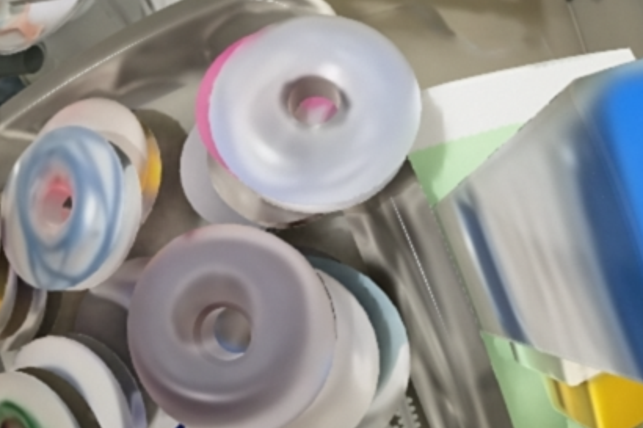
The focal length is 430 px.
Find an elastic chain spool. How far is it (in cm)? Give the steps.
Position in the image: (289, 342)
Endpoints: (155, 254), (308, 407)
Span in the image = sqrt((308 - 155)**2 + (407 - 254)**2) = 216 px
Real span ~ 5.3 cm
Distance from the camera = focal length * real span / span in the image = 430 * 5.3 / 216 = 10.6 cm
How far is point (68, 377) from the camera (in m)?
0.12
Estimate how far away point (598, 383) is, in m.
0.11
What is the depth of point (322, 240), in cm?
15.0
